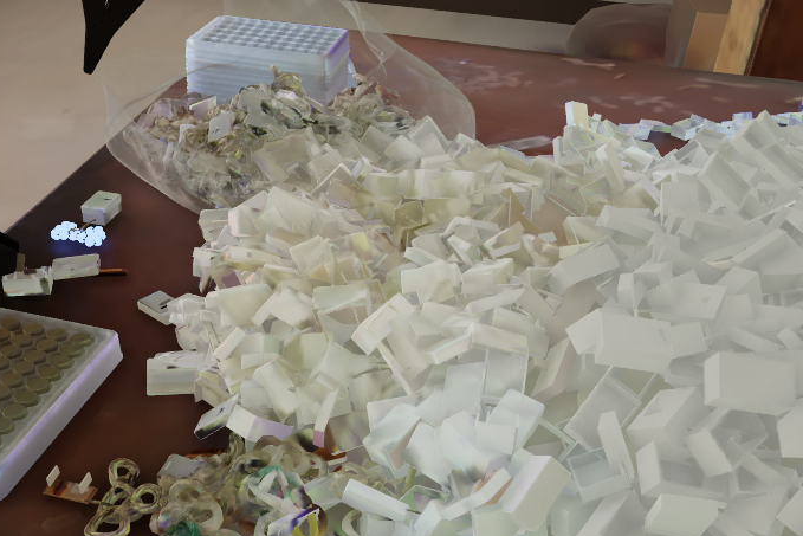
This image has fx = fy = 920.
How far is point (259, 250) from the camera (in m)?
0.517
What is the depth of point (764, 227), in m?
0.461
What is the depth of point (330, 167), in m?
0.588
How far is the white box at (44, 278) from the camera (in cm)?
55.6
